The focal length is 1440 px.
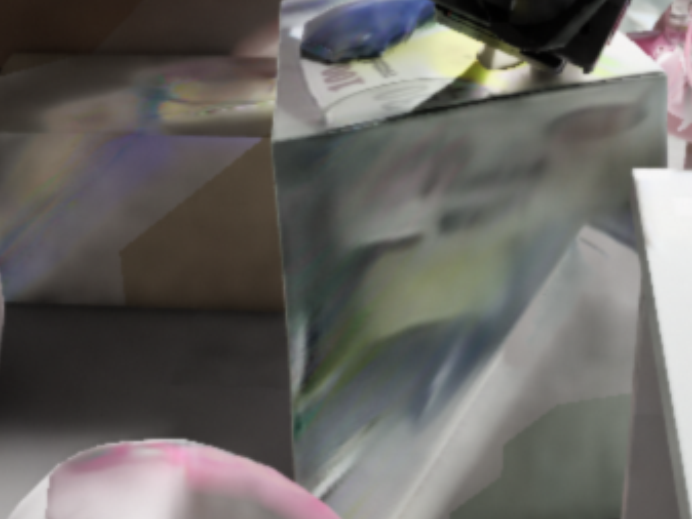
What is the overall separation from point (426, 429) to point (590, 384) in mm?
95

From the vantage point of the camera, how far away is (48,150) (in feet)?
3.520

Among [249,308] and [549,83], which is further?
[249,308]

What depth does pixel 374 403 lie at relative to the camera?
0.795m

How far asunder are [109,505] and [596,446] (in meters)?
0.279

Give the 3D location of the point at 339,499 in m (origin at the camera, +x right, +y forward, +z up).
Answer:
(-0.004, 0.823, -0.137)

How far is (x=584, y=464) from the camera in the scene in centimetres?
83.7

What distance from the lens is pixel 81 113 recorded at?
3.593 feet

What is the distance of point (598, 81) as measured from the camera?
28.80 inches

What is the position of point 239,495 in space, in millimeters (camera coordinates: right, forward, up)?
(-56, 761, -125)

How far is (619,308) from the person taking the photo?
786 mm

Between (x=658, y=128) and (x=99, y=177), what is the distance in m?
0.481

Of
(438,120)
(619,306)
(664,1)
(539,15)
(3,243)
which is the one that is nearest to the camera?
(539,15)

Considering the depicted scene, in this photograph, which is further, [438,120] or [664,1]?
[664,1]

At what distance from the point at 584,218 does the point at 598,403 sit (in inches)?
4.61

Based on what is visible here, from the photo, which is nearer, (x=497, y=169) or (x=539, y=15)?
(x=539, y=15)

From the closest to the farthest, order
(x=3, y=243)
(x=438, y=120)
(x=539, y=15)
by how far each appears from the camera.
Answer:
(x=539, y=15)
(x=438, y=120)
(x=3, y=243)

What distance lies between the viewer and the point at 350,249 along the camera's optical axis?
0.753 metres

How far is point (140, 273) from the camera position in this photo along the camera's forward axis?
112.0 centimetres

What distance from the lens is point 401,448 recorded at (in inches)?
31.89

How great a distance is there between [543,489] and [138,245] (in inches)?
16.06

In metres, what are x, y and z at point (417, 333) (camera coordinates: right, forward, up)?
(0.039, 0.779, -0.040)

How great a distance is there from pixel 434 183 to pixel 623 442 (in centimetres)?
20.5
